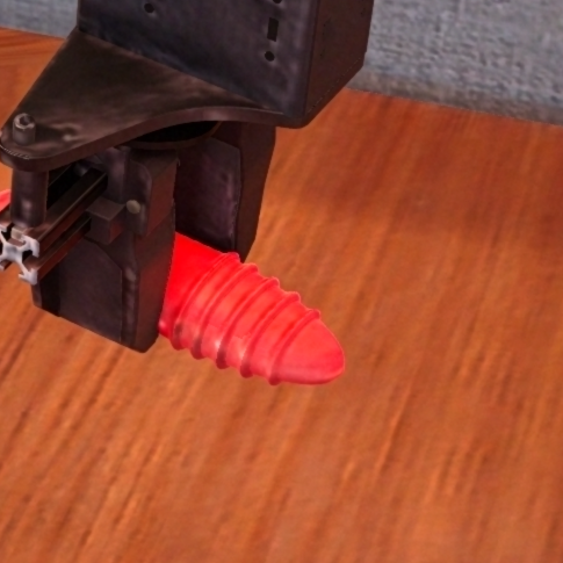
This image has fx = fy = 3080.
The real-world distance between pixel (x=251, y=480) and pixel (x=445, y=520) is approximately 4.4 centimetres.
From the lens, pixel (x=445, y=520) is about 67.1 centimetres away.
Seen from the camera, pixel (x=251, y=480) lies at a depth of 68.0 centimetres.
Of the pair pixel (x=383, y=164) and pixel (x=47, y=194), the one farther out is pixel (x=383, y=164).
